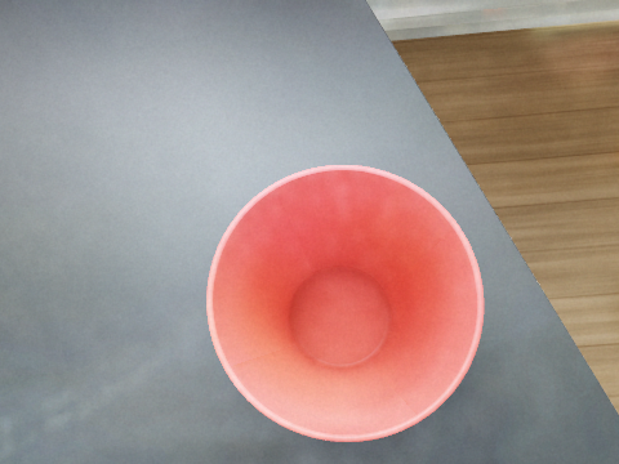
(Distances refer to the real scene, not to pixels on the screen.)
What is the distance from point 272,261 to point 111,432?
117mm

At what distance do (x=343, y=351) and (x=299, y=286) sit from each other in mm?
34

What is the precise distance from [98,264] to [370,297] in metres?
0.127

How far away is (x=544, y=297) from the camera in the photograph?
27.4cm

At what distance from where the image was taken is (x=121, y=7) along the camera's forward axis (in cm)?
30.9

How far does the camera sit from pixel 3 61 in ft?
1.003

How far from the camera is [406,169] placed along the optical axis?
288 mm

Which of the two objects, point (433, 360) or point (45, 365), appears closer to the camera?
point (433, 360)

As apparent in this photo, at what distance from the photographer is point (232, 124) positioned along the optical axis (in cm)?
29.5

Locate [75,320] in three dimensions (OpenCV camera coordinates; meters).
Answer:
(-0.107, 0.041, 0.279)

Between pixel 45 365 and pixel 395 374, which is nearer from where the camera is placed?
pixel 395 374

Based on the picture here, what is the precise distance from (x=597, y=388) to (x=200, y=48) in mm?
242

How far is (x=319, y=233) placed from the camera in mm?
230

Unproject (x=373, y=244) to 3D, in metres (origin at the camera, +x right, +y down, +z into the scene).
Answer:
(0.024, 0.005, 0.236)

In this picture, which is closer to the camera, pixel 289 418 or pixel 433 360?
pixel 289 418

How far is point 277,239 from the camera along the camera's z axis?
0.698ft

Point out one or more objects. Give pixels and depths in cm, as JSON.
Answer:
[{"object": "coral-pink cup", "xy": [332, 340], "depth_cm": 27.0}]

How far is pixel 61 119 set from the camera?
0.299m
